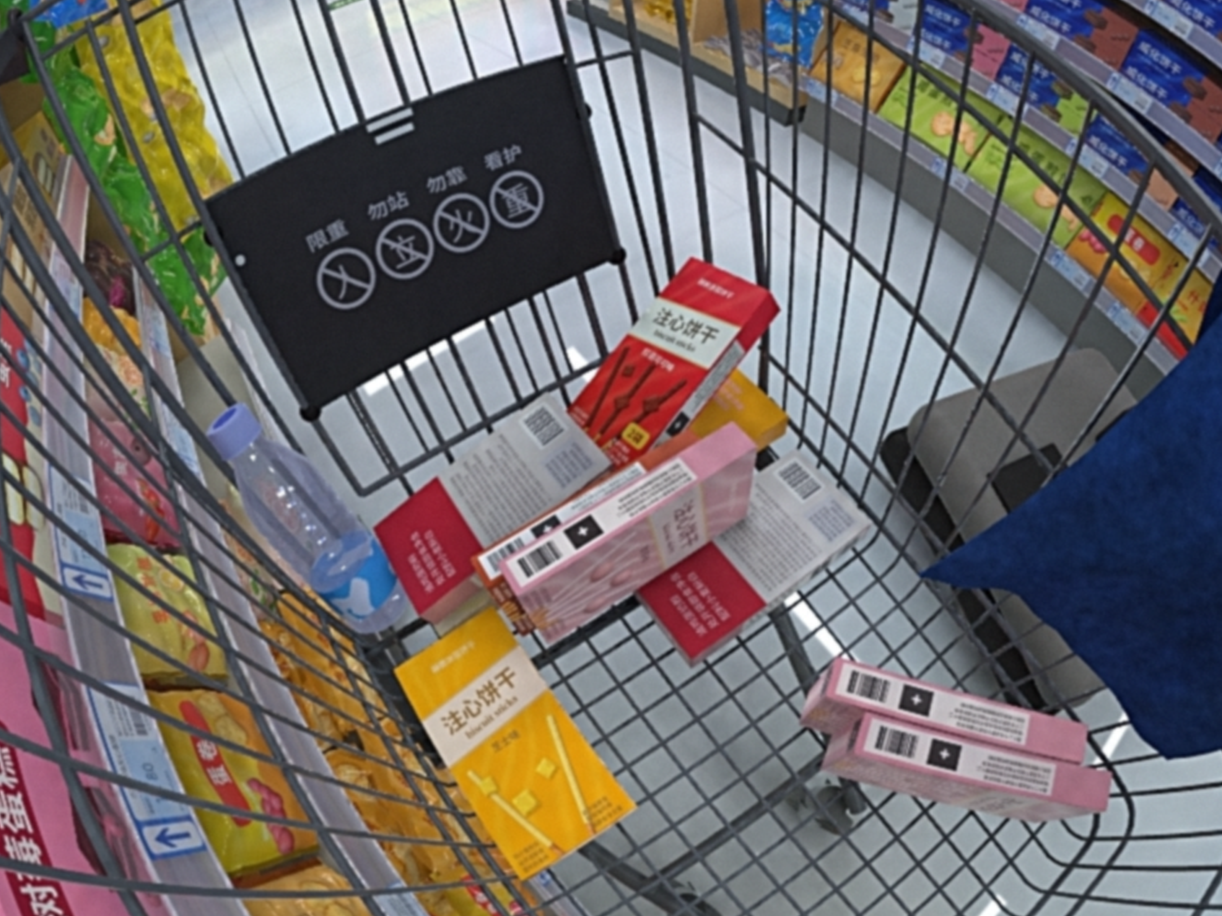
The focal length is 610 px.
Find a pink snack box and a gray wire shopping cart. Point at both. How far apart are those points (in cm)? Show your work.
Pink snack box: pixel (654, 513), depth: about 32.1 cm
Gray wire shopping cart: pixel (391, 277), depth: about 32.4 cm
Difference in the image plane: about 20.8 cm
Depth difference = 32.4 - 32.1 = 0.3 cm
Total distance = sqrt(difference in the image plane^2 + depth difference^2) = sqrt(20.8^2 + 0.3^2) = 20.8 cm
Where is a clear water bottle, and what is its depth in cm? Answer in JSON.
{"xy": [308, 524], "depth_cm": 31.2}
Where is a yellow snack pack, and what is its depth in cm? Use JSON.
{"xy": [500, 765], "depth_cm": 31.7}
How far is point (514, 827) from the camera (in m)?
0.30
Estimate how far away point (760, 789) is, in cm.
71.8
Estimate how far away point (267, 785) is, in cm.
31.9
